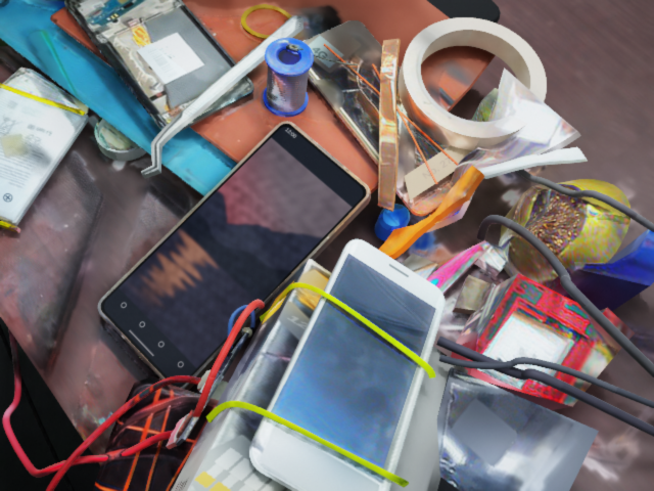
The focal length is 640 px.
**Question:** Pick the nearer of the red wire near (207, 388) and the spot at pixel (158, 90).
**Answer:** red wire near (207, 388)

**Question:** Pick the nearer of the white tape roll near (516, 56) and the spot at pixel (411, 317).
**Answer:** spot at pixel (411, 317)

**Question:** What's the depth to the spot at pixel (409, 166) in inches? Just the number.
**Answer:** 16.9

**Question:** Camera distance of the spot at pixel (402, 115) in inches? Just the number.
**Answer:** 17.3

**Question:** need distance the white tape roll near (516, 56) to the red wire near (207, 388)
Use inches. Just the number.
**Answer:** 12.8

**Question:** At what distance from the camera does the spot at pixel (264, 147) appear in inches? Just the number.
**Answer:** 16.3

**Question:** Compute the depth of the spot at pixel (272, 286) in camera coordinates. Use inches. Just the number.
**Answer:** 15.2

